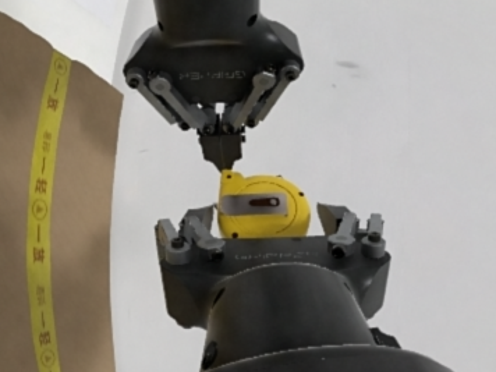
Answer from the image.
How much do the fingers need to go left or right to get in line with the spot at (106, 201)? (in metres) 0.13 metres left, approximately.
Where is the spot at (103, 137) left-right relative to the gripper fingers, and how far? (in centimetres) About 13 centimetres left.
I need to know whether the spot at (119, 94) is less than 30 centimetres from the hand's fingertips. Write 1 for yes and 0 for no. 1
